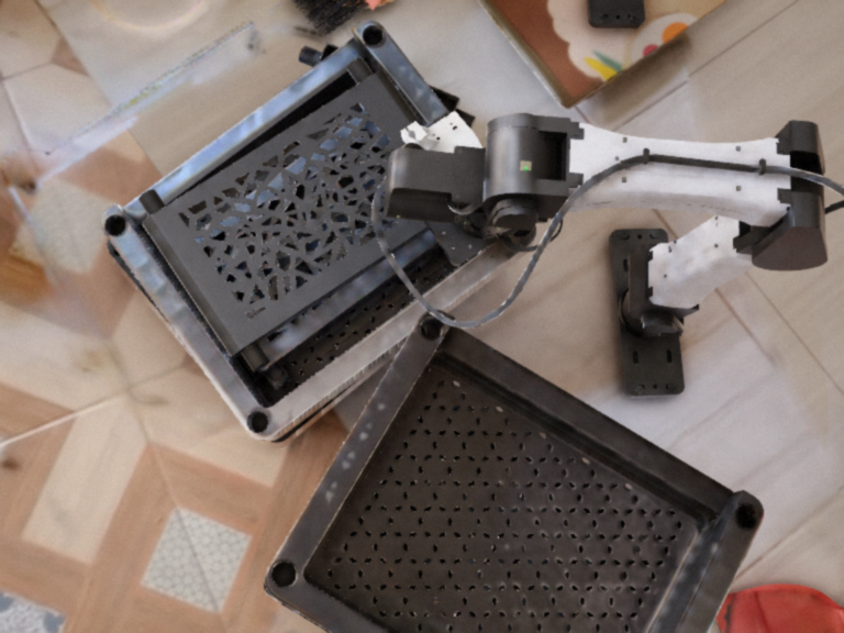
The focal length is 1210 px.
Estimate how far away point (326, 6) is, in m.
1.440
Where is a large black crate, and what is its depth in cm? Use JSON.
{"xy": [689, 552], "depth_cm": 113.6}
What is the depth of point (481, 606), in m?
1.105
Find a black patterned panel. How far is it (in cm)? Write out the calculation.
Pixel: (289, 307)
Edges: (186, 291), (383, 160)
Size in the image = √((383 − 186)² + (291 − 160)²) = 237 px
True size ≈ 23.6 cm
Depth = focal length × true size / size in the image = 1210 × 23.6 / 237 = 120.5 cm
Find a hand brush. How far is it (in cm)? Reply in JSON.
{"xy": [329, 22], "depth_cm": 143.8}
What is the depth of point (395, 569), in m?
1.103
